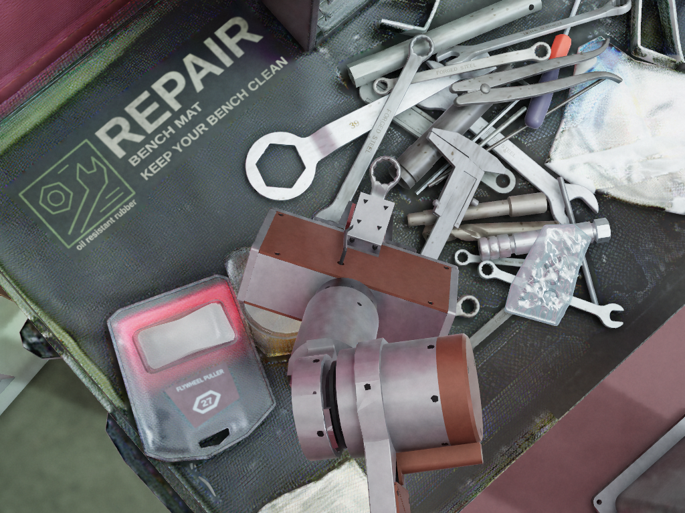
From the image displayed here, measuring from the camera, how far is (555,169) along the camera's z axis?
1.045 metres

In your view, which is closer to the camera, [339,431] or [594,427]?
[339,431]

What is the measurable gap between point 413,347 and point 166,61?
458mm

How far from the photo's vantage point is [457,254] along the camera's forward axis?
1.026 meters

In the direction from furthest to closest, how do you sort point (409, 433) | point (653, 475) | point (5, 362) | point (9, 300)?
point (5, 362) > point (653, 475) > point (9, 300) > point (409, 433)

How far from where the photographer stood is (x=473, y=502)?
1461 millimetres

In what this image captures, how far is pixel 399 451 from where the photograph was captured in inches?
27.41

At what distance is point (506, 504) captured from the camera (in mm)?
1463

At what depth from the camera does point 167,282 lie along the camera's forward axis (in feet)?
3.328

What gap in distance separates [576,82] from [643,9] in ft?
0.348

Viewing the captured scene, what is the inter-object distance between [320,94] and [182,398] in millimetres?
290

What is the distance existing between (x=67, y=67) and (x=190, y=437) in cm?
33.3

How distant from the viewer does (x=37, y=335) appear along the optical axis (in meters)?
0.997

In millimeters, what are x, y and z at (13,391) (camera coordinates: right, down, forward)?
(-469, 192, 1699)

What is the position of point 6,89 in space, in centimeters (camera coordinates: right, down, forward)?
(-29.9, -14.9, 106.1)

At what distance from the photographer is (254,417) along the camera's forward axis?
99.6 cm

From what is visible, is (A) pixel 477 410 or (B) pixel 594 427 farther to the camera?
(B) pixel 594 427
